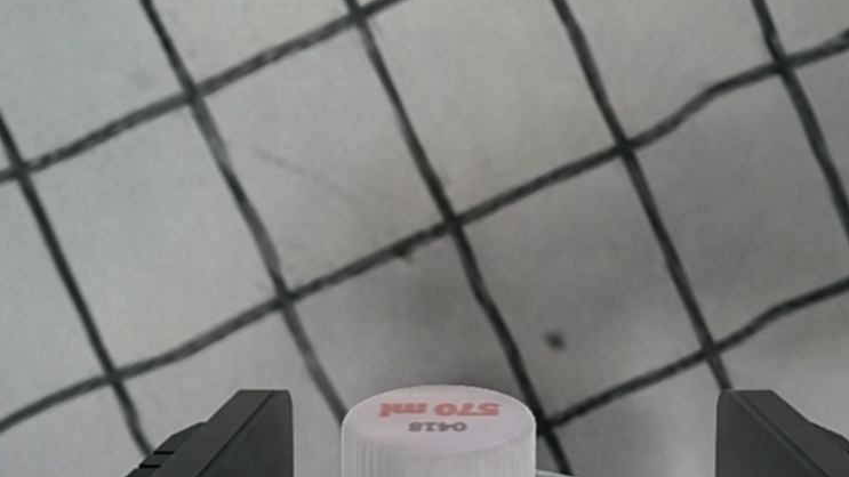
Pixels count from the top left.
point (322,399) forward distance from tips along the tool axis - 1.8 inches
point (322,399) lateral offset from jaws - 1.5 inches left
